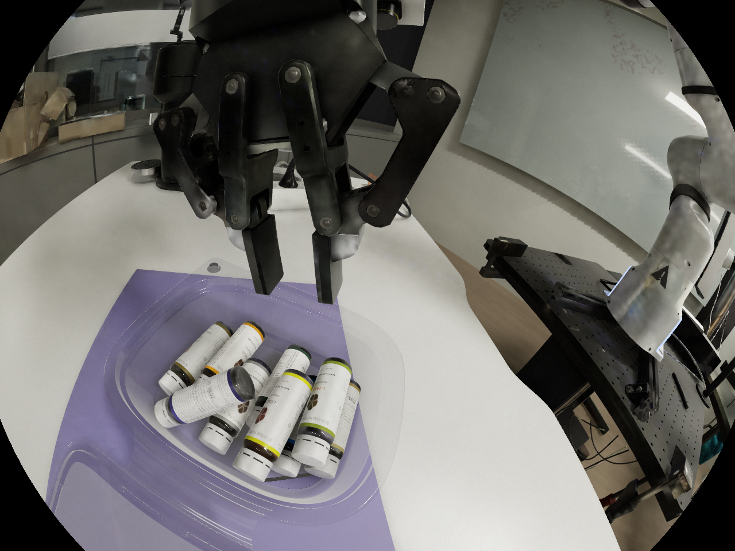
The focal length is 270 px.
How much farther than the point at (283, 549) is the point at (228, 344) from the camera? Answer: 92mm.
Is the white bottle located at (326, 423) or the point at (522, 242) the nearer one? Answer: The white bottle located at (326, 423).
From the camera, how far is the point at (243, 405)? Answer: 160mm.
